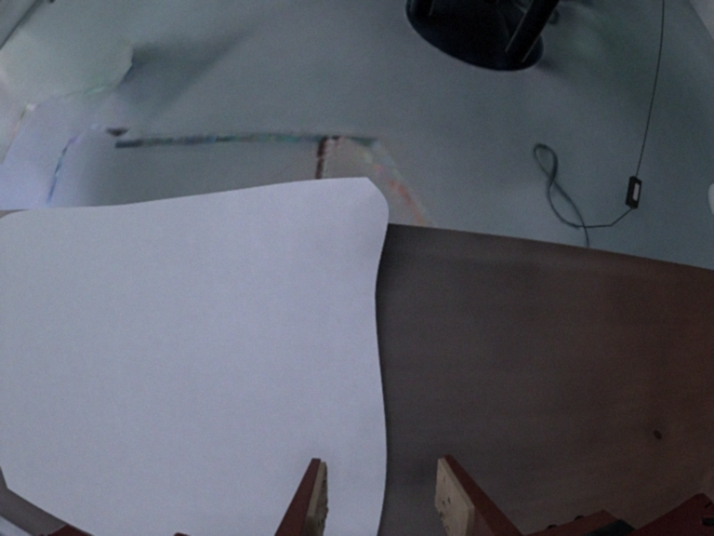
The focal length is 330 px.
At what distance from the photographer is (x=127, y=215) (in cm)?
15.1

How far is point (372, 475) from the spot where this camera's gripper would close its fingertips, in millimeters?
24

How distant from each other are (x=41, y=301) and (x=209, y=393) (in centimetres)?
13.6

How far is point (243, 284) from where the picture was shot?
0.14 meters

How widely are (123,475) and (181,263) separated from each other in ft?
0.42

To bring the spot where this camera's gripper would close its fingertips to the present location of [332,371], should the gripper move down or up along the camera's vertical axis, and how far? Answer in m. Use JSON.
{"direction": "up", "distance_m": 0.039}

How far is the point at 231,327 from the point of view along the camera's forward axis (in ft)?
0.47

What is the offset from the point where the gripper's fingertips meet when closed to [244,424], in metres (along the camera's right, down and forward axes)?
(-0.061, -0.012, 0.025)

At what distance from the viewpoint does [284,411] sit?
13.7cm

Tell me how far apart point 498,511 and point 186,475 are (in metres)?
0.14

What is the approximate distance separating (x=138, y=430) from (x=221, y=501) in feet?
0.18

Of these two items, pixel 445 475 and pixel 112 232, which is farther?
pixel 112 232

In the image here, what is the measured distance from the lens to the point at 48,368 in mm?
138

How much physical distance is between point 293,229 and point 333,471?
111 millimetres

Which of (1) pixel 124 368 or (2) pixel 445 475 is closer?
(2) pixel 445 475

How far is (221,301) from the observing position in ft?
0.47

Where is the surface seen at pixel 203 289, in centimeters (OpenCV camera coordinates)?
(-7.2, 1.0, 14.5)

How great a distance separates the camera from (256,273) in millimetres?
144

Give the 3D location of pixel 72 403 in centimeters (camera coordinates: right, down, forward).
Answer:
(-16.7, 7.9, 13.5)

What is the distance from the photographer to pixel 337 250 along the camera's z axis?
0.14 meters

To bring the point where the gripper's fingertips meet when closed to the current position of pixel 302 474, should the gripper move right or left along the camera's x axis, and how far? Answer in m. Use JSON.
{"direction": "left", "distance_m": 0.035}

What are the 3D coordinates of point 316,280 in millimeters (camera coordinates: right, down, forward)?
(-17, 5, 142)

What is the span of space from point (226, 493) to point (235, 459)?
0.073 feet

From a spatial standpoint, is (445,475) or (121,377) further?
(121,377)

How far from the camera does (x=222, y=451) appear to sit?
134mm
